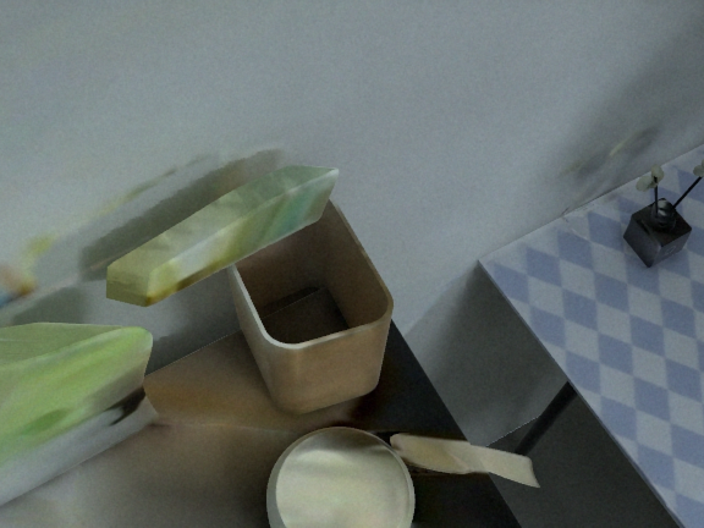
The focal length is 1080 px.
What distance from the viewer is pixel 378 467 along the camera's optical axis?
75.6 centimetres

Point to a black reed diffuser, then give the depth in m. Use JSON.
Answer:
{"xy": [654, 234], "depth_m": 1.059}

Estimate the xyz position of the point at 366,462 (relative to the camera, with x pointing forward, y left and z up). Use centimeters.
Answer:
(75.7, -1.0, -13.9)

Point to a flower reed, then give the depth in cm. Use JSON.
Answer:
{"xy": [658, 174], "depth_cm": 98.4}

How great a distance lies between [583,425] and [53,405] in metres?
1.246

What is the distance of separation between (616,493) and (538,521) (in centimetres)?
13.8

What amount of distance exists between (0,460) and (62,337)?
0.371 feet

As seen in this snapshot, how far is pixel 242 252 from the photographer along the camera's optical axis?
0.713 m

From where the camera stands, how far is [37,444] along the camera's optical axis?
28.56 inches

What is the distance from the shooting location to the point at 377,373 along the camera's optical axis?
79.3 centimetres

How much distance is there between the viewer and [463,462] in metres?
0.796

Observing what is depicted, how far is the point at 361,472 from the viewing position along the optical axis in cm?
75.3

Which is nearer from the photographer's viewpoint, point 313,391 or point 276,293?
point 313,391

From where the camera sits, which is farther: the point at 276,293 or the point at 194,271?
the point at 276,293

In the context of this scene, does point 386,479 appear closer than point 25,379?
No

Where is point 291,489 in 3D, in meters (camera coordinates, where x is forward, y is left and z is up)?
(0.745, 0.042, -0.155)

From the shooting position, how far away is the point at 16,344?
660 mm

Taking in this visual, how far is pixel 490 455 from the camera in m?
0.833

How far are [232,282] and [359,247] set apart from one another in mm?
96
